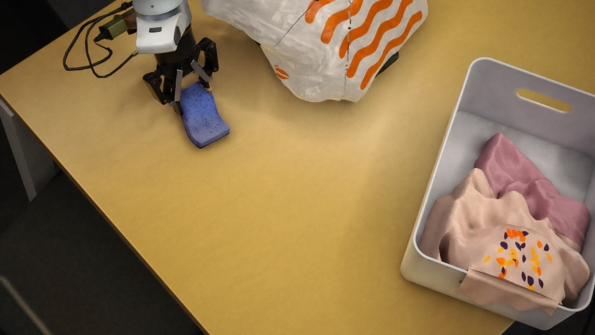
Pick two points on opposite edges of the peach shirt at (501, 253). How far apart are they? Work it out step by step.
Physical size ≈ 17.2 cm
Edges: (466, 294), (533, 218)
Size in the image = sqrt((533 - 466)^2 + (294 - 218)^2) = 101 px
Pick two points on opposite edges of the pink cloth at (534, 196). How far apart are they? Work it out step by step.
Physical size ≈ 24.0 cm
Edges: (481, 150), (584, 239)
Size in the image = sqrt((584 - 481)^2 + (239 - 150)^2) = 136 px
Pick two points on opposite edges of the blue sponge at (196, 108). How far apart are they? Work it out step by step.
Physical size ≈ 11.1 cm
Edges: (185, 88), (214, 142)
Size in the image = sqrt((214 - 185)^2 + (142 - 88)^2) = 61 px
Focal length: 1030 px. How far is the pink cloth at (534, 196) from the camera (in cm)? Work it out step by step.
Distance = focal length * physical size / size in the image = 1030 * 24.0 / 136 = 181.8 cm
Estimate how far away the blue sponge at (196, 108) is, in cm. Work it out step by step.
Distance = focal length * physical size / size in the image = 1030 * 11.1 / 61 = 187.4 cm
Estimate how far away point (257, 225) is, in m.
1.768
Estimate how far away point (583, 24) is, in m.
2.013
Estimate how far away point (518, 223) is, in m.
1.683
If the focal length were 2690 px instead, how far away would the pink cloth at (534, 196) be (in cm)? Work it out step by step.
Distance = focal length * physical size / size in the image = 2690 * 24.0 / 136 = 474.7 cm
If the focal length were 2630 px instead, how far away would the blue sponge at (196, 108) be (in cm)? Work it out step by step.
Distance = focal length * physical size / size in the image = 2630 * 11.1 / 61 = 478.6 cm
